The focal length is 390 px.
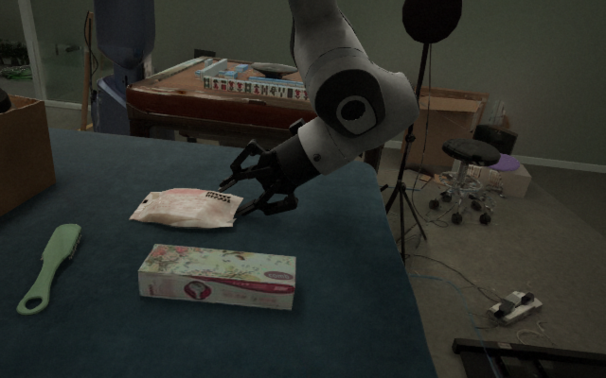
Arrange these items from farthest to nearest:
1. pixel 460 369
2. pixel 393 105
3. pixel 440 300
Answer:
pixel 440 300 → pixel 460 369 → pixel 393 105

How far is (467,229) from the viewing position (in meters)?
2.322

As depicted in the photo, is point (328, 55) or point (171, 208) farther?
point (171, 208)

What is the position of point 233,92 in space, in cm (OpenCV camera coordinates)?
(-28.2, -39.3, 157.4)

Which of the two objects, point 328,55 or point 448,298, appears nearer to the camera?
point 328,55

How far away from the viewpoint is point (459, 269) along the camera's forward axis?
6.341 feet

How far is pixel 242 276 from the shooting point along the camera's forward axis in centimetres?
47.8

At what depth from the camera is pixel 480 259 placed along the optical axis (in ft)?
6.686

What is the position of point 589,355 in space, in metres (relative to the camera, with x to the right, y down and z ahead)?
(1.053, 0.615, 1.431)

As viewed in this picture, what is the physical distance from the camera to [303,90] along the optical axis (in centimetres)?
155.9

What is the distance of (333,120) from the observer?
50.8cm

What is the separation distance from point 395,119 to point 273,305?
11.97 inches

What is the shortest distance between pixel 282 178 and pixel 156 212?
0.695ft

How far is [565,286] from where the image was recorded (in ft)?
6.219

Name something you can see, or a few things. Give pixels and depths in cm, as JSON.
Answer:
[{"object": "stool", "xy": [458, 147], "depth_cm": 224.9}, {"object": "floral carton", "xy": [247, 283], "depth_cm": 47.5}, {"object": "power strip", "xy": [504, 312], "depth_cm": 160.5}, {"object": "green comb", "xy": [60, 249], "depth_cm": 52.9}, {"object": "white packet", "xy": [154, 208], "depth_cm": 63.9}]

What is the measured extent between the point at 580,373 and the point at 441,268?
67.1 centimetres

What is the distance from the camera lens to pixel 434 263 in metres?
1.962

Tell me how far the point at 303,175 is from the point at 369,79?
0.188 m
